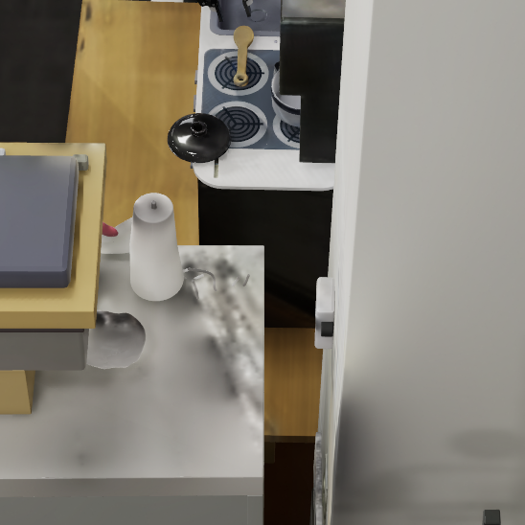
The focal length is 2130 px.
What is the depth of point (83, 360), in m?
3.240
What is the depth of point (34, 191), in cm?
322.4
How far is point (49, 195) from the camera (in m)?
3.220
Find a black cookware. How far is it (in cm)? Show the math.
Pixel: (192, 144)
Opposite edges: (167, 137), (230, 137)
Size in pixels = 230 - 167 = 63 px
Real size ~ 11.8 cm
Depth = focal length * real size / size in pixels = 2130 * 11.8 / 63 = 399.0 cm
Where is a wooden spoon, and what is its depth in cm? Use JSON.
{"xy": [242, 44], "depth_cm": 416.7}
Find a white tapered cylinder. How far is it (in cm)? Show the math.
Pixel: (155, 277)
Opposite edges: (130, 247), (177, 246)
Size in pixels = sqrt((177 - 130)**2 + (247 - 246)**2) = 47 px
Real size ~ 7.5 cm
Depth = focal length * real size / size in pixels = 2130 * 7.5 / 47 = 339.9 cm
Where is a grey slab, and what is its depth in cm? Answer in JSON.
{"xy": [45, 345], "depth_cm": 320.2}
